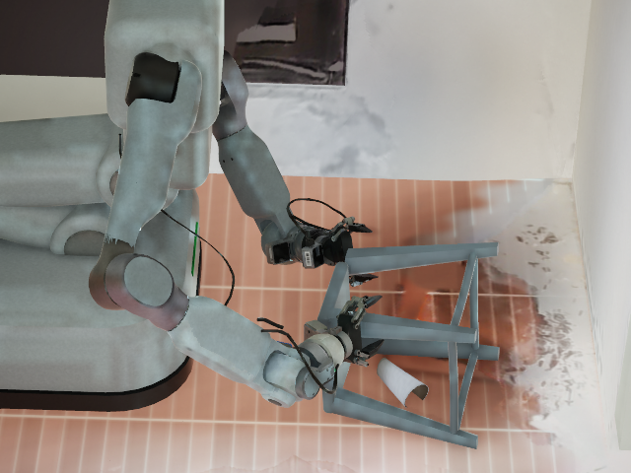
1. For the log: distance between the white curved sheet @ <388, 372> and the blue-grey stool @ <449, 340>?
About 1.0 ft.
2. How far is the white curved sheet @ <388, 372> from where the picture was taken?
About 14.1 ft.
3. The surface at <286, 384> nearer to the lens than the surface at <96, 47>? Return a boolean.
True
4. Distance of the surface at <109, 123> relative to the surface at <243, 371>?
About 2.0 ft.
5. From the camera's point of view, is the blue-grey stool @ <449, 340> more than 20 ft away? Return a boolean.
False
